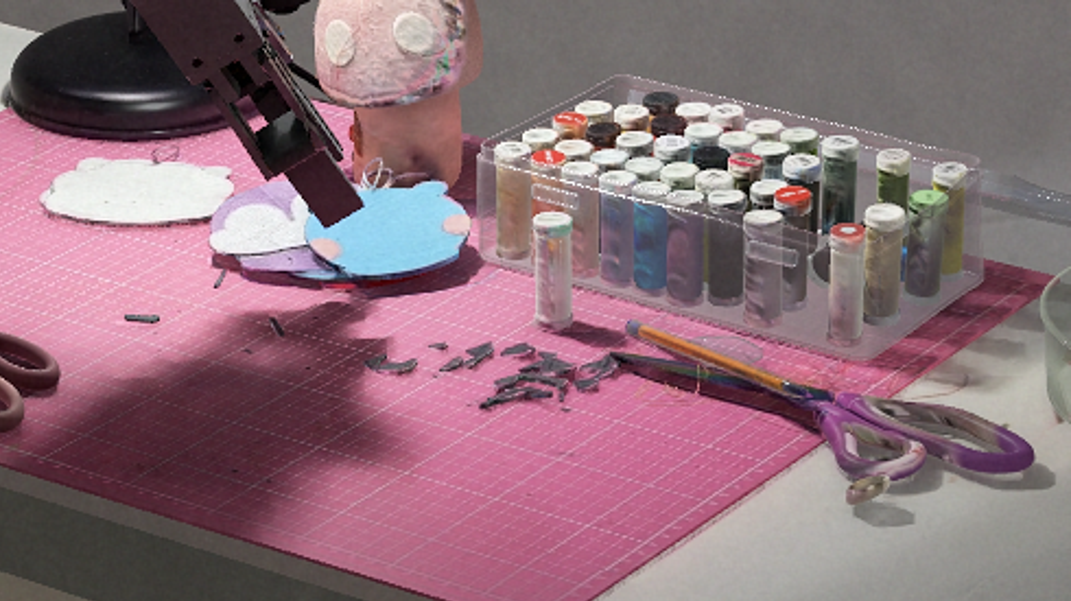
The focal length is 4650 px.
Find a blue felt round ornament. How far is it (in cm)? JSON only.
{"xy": [418, 230], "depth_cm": 235.5}
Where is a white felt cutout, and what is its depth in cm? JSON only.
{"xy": [88, 193], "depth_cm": 245.0}
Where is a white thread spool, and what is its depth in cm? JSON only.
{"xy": [556, 307], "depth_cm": 227.8}
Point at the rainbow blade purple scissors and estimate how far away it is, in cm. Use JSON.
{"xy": [873, 414], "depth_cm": 216.3}
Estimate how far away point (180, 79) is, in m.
2.541
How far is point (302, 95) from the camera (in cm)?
227.9
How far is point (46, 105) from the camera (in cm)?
253.9
